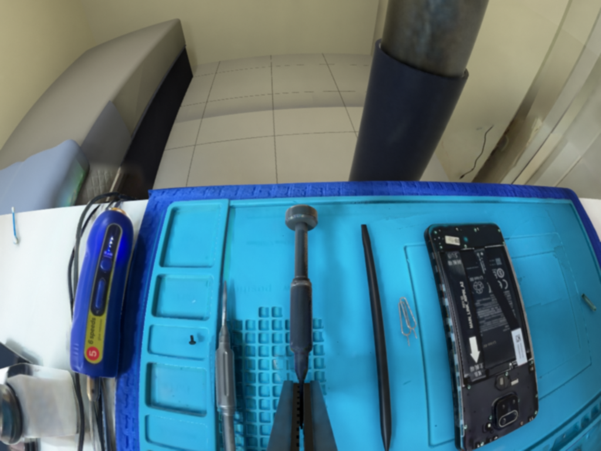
In this image, the depth of the screwdriver at (304, 221) is roughly 15.4cm.
In this image, the depth of the dark cables at (108, 437) is roughly 10.2cm.
The distance of the screwdriver at (304, 221) from the dark cables at (108, 437) is about 20.1cm.
For point (532, 103) versus point (71, 98), the deeper object is point (71, 98).
